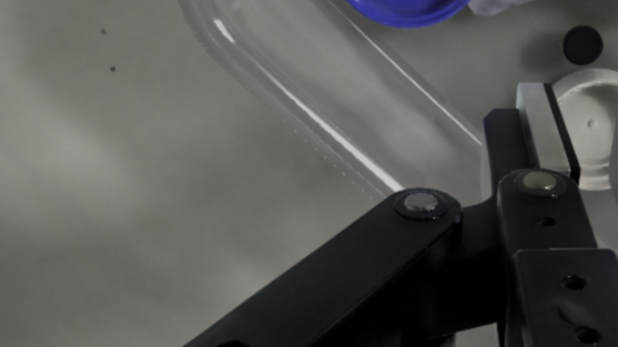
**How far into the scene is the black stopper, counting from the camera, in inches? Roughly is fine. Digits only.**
8

